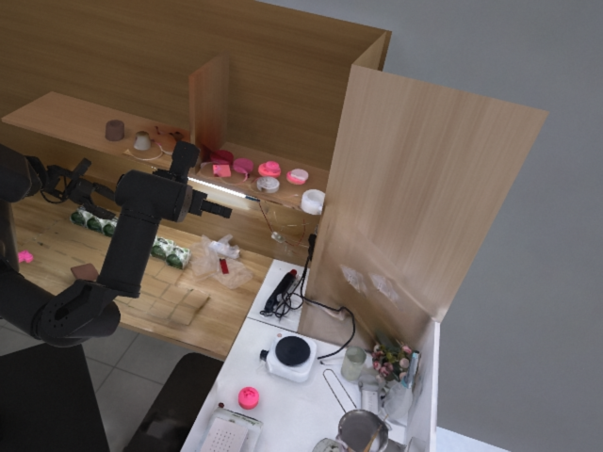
The metal pot at pixel 361,432 or the white hot plate at pixel 288,358: which one is nearer the camera?
[A] the metal pot
[B] the white hot plate
-> A
Could you work out the distance between the metal pot at pixel 361,432 and the pink mould at pixel 252,400?
[A] 0.4 metres
[B] 0.5 metres
[C] 1.0 metres
[D] 0.7 metres
-> A
Does pixel 388,358 lie beyond 3 metres of the camera?
[A] Yes
[B] No
-> B
